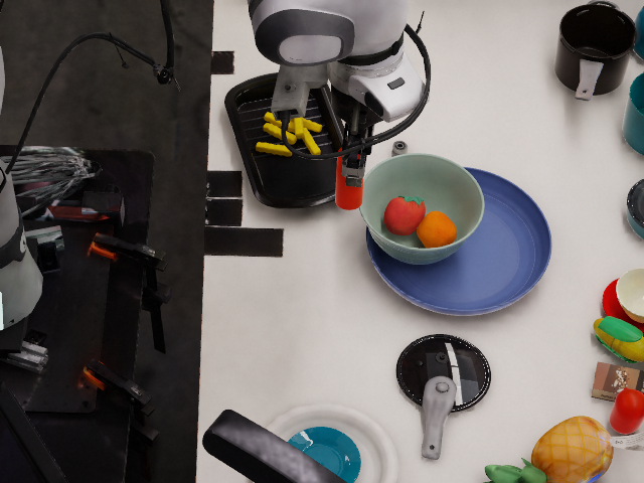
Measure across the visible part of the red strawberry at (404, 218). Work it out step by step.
Actual size ≈ 5.2 cm
Opposite edges: (404, 196), (404, 235)
Size in pixels = 235 − 196 = 39 px
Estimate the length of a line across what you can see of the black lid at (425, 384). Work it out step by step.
Actual size ≈ 10.7 cm
Opposite edges: (396, 362), (461, 410)
Size in pixels = √((461 − 396)² + (410 − 362)²) = 81 px
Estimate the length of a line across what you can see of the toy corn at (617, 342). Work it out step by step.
Actual size ≈ 4.3 cm
Opposite edges: (611, 352), (630, 324)
Size in pixels = √((630 − 611)² + (352 − 324)²) = 34 px
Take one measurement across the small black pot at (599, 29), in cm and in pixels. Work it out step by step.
Actual size ≈ 10.7 cm
Opposite edges: (557, 44), (630, 55)
Size in pixels = √((630 − 557)² + (55 − 44)²) = 74 px
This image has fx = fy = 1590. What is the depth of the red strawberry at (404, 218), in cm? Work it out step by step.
Distance = focal length × actual size / size in pixels = 1590 × 5.2 / 39 = 212.0 cm
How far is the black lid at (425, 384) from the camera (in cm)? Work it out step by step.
Distance = focal length × actual size / size in pixels = 1590 × 10.7 / 81 = 210.0 cm
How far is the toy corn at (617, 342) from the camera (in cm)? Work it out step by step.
Distance = focal length × actual size / size in pixels = 1590 × 4.3 / 34 = 201.1 cm
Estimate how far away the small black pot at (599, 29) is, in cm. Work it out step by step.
Distance = focal length × actual size / size in pixels = 1590 × 10.7 / 74 = 229.9 cm
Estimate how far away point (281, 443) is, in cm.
144.4
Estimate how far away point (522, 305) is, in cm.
210.9
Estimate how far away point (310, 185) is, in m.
2.23
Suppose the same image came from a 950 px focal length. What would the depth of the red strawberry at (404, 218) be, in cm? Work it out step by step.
Distance = focal length × actual size / size in pixels = 950 × 5.2 / 39 = 126.7 cm
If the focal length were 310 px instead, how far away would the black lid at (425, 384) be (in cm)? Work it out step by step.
Distance = focal length × actual size / size in pixels = 310 × 10.7 / 81 = 41.0 cm
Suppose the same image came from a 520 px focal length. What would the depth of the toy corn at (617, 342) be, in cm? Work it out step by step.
Distance = focal length × actual size / size in pixels = 520 × 4.3 / 34 = 65.8 cm
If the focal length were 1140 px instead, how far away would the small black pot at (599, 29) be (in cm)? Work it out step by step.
Distance = focal length × actual size / size in pixels = 1140 × 10.7 / 74 = 164.8 cm
